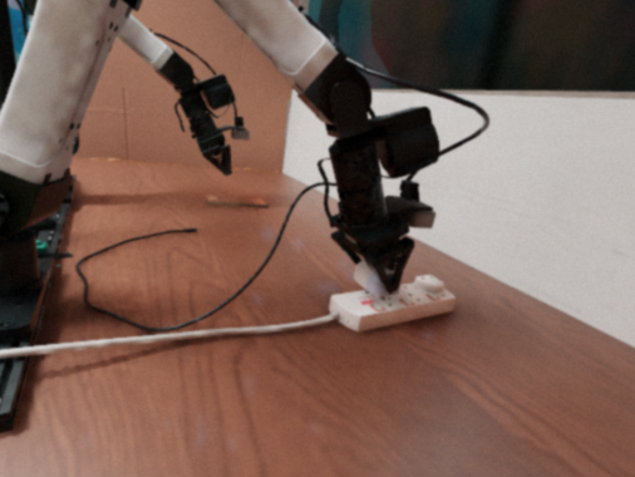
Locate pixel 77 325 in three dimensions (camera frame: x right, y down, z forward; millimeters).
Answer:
(-267, 98, 428)

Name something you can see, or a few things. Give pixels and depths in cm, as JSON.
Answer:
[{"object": "white power strip", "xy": [368, 316], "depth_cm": 47.5}]

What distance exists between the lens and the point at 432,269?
0.74 meters

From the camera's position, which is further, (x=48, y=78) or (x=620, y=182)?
(x=620, y=182)

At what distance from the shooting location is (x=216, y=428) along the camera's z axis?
12.32 inches

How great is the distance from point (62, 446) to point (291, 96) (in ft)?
4.94

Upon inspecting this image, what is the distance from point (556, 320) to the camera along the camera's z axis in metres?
0.58

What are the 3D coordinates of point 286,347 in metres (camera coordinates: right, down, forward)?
(-0.034, 0.128, 0.432)

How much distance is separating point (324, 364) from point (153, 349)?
0.604 feet

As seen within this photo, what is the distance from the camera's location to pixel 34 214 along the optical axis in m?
0.39

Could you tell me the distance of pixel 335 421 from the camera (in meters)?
0.33

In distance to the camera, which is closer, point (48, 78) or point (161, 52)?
point (48, 78)

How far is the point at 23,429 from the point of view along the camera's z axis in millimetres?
296

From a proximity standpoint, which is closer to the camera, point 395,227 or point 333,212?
point 395,227

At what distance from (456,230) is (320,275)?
370 mm

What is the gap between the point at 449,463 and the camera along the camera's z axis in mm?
300

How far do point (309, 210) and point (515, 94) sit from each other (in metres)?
0.60

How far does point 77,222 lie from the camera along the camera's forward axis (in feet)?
2.43
